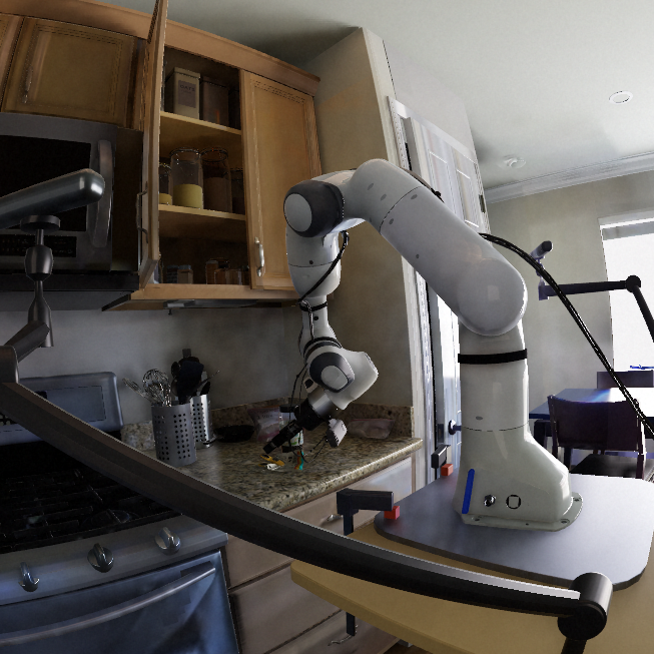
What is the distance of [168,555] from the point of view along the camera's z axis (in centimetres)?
58.2

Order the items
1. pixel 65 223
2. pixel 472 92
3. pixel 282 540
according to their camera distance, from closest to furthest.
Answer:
pixel 282 540 < pixel 65 223 < pixel 472 92

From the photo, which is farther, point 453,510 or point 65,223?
point 65,223

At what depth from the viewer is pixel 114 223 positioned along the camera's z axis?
85.0 centimetres

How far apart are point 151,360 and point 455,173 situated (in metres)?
1.404

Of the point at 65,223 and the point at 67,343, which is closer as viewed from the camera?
the point at 65,223

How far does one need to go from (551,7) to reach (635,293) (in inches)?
47.79

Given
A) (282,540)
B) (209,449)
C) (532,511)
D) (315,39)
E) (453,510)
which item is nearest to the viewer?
(282,540)

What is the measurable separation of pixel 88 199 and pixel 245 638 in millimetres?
955

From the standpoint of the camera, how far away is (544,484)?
19.64 inches

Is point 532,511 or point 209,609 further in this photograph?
point 209,609

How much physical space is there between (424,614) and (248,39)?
178.5cm

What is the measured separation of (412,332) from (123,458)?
1161mm

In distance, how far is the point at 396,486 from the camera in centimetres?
117.3

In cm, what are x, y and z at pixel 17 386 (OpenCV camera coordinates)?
(-19.1, 3.7, 20.2)

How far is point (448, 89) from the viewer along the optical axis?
1.787 metres

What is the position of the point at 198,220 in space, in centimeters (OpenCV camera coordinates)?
(-40.1, -33.8, 122.6)

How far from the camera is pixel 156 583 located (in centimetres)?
56.1

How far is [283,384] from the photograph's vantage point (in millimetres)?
1707

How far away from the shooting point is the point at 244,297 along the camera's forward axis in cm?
122.9

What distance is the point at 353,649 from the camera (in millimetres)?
1011

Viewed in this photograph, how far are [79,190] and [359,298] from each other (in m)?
1.198

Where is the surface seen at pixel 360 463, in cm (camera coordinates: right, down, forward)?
(9.2, 36.0, 105.1)
